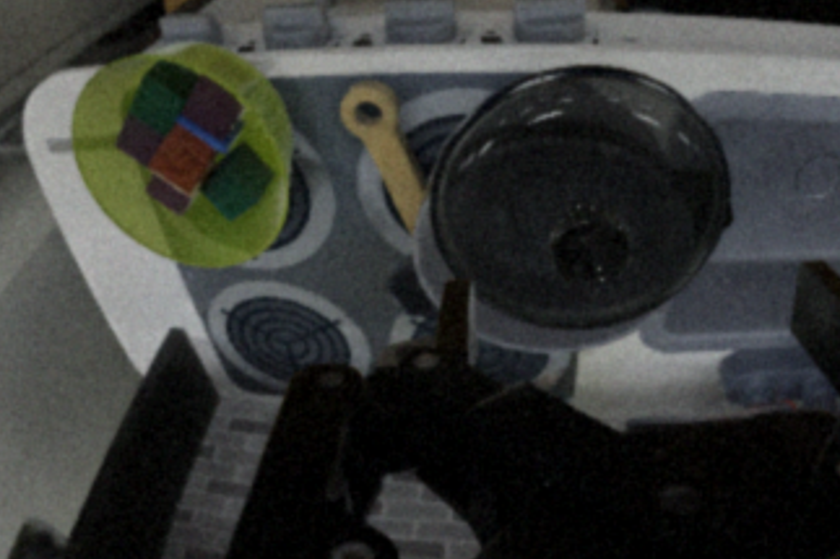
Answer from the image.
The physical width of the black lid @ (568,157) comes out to 11.9cm.
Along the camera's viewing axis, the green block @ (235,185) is 29.4cm out.
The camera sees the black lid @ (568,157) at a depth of 22.5cm.
